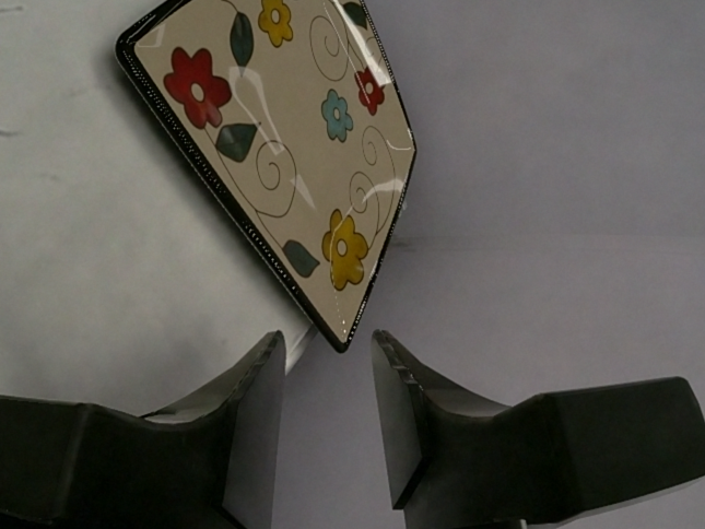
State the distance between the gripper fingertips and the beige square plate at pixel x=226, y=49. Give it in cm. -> 13.6 centimetres.
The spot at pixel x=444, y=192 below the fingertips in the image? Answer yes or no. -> No.
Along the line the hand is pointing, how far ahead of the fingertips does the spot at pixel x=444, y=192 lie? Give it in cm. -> 26.8 centimetres in the pointing direction.
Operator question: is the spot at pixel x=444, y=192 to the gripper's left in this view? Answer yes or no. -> No.
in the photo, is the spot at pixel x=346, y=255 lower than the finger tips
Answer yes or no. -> No.
